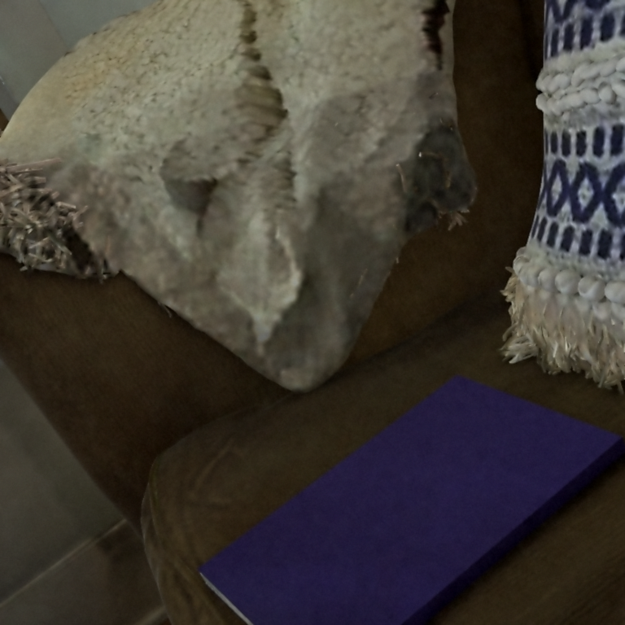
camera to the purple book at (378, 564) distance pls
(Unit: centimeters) 56.2 cm
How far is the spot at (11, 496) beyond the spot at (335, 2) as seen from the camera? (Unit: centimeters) 44.8 cm
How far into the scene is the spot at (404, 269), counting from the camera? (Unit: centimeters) 93.6 cm
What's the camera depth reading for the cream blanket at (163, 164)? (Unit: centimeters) 82.7 cm
